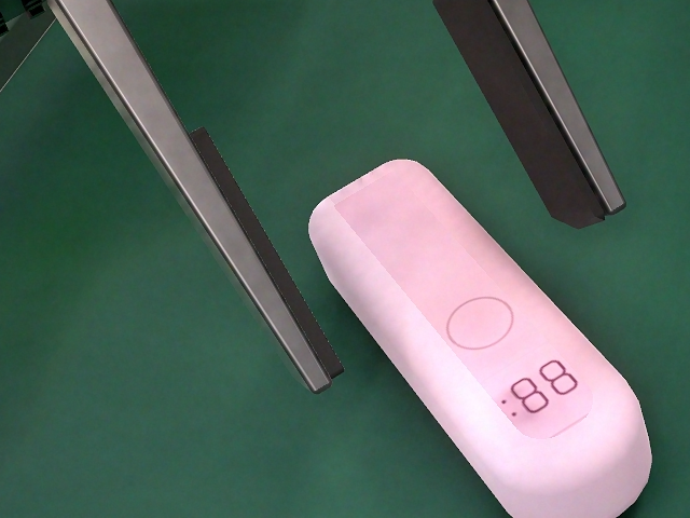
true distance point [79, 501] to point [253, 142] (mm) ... 108
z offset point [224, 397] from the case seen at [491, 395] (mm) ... 54
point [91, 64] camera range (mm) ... 286
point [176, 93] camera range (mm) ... 412
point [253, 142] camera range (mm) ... 387
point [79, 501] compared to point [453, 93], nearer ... point [79, 501]
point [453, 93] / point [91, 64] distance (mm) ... 118
